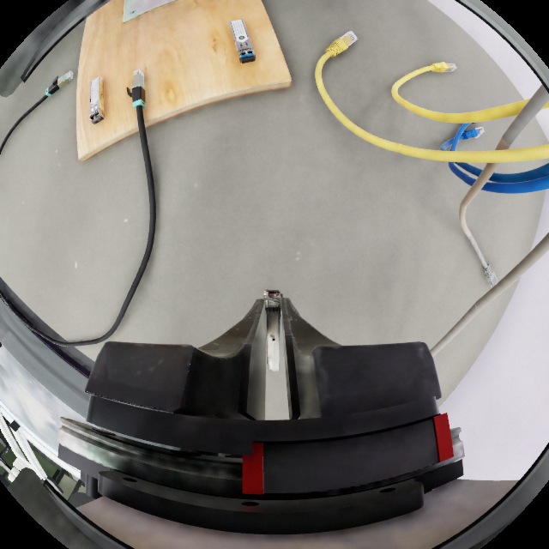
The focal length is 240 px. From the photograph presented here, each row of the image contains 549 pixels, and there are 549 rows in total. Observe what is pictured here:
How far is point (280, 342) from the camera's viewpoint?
23.2 centimetres

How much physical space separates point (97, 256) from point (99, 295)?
4.5 centimetres

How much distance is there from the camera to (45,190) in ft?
0.58

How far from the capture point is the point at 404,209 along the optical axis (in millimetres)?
203

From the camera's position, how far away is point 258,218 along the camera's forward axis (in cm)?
20.1

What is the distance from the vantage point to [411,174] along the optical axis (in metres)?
0.20

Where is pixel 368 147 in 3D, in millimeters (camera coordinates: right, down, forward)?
(88, -119, 188)

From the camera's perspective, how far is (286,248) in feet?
0.68

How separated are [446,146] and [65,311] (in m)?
0.47

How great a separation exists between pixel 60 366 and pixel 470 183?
19.88 inches

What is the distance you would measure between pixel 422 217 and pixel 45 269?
445mm

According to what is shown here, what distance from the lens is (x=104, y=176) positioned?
0.595 feet

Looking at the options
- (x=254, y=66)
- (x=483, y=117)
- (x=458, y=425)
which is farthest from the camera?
(x=458, y=425)

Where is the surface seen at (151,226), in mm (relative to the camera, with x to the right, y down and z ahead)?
(-112, -43, 192)

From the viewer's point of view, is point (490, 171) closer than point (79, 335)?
Yes

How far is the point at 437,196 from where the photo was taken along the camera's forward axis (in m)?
0.20

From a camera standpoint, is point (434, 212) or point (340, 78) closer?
point (340, 78)
